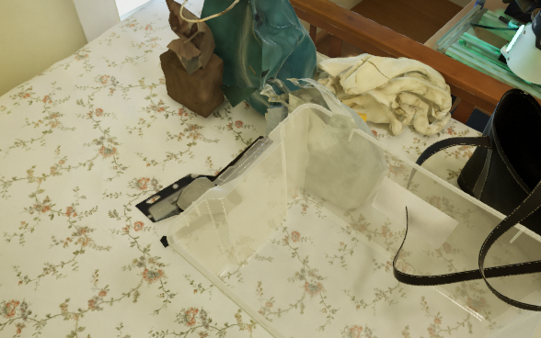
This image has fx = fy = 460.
What's the z-distance of the surface at <125, 47> from the camera?
Options: 25.3 inches | 52.5 inches
52.5 inches

20 inches: is the crumpled cream cloth at <366, 92> farther than that from the camera?
Options: Yes | No
Yes

Tell me how far into the scene the surface at <108, 204> sits, measured from the camera.
Options: 40.4 inches | 24.6 inches | 66.4 inches
40.4 inches

Checking: how far is the black bag at <519, 150> from my camera right now?
Options: 18.6 inches | 9.2 inches | 38.0 inches | 77.3 inches
38.0 inches

What is the distance between the camera and the brown paper bag at <186, 81>?
Options: 21.4 inches | 43.2 inches
43.2 inches

how far away is the translucent plastic bag at <322, 140> from the camera in this shot
Options: 17.1 inches | 4.0 inches | 35.2 inches | 8.3 inches
35.2 inches

